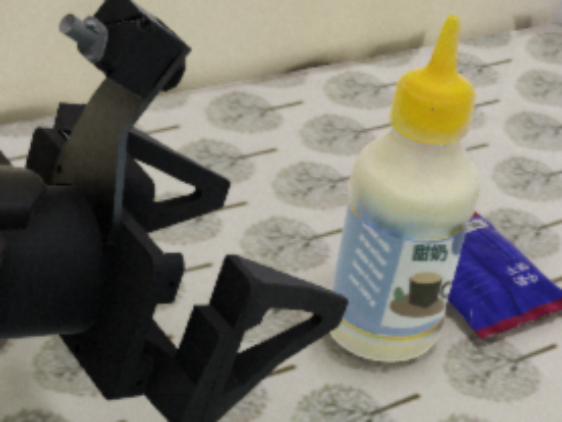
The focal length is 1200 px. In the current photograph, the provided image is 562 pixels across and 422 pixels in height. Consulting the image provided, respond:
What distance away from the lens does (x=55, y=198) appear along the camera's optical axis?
17.82 inches

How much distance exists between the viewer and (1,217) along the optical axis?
42.6 centimetres

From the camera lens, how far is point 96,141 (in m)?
0.451

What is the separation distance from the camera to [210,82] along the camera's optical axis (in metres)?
0.818

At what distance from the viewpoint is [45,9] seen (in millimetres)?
729

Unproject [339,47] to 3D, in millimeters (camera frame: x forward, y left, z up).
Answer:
(855, -42, 115)

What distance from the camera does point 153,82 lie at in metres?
0.436

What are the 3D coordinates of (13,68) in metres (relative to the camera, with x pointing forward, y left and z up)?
(0.740, 0.158, 0.084)

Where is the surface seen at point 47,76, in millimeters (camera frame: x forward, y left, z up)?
(755, 141, 81)

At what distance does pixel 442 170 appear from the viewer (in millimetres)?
539

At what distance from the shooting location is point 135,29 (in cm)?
42.0

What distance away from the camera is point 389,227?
54.7cm
